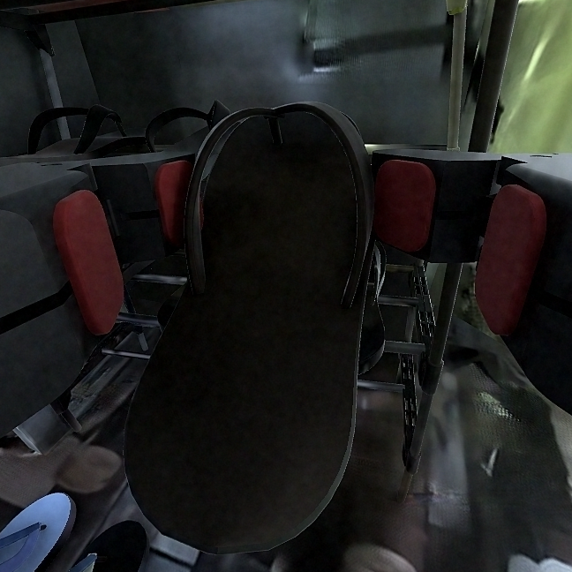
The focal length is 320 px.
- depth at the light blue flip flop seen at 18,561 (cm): 43.1
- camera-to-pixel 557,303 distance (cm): 6.1
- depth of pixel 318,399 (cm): 10.8
